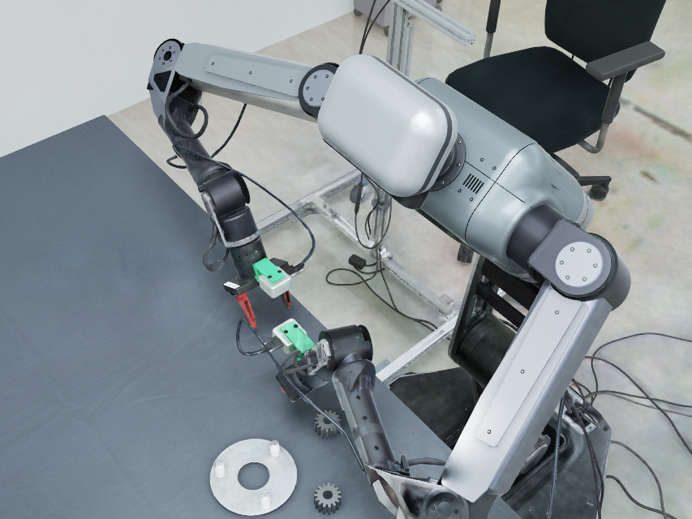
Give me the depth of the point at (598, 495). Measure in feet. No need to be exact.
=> Close to 7 feet.
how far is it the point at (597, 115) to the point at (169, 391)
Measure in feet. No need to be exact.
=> My estimate is 6 feet.
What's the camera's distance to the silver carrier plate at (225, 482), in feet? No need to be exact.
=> Roughly 5 feet.
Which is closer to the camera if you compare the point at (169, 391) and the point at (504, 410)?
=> Should be the point at (504, 410).
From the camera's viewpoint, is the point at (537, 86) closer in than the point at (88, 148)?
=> no
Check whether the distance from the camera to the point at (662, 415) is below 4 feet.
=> no
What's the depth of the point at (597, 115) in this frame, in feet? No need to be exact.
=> Depth: 9 feet.
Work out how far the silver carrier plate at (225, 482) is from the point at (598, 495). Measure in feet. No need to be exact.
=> About 3 feet.
